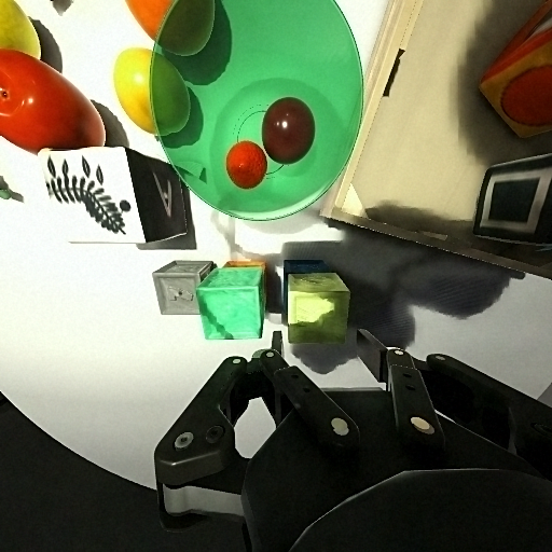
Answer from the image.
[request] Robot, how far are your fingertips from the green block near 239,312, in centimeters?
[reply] approx 7.1 centimetres
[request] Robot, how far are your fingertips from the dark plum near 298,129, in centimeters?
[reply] approx 18.1 centimetres
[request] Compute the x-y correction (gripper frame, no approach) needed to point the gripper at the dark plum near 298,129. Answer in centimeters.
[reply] left by 1.6 centimetres, up by 17.8 centimetres
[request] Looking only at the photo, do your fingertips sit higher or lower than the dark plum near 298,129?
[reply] lower
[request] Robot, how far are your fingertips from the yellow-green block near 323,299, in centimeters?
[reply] approx 3.4 centimetres
